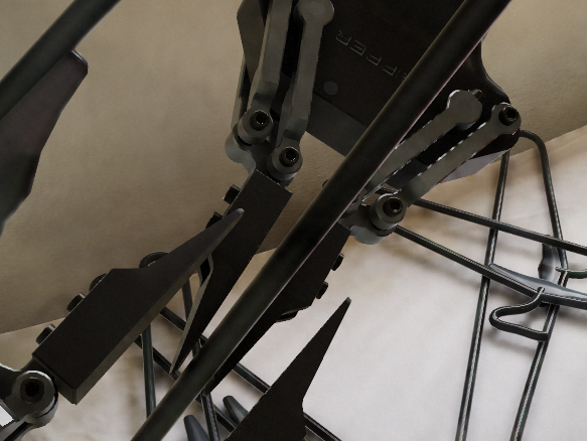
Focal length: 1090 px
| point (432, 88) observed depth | 0.222m |
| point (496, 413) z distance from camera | 0.745m |
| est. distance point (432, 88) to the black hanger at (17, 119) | 0.101m |
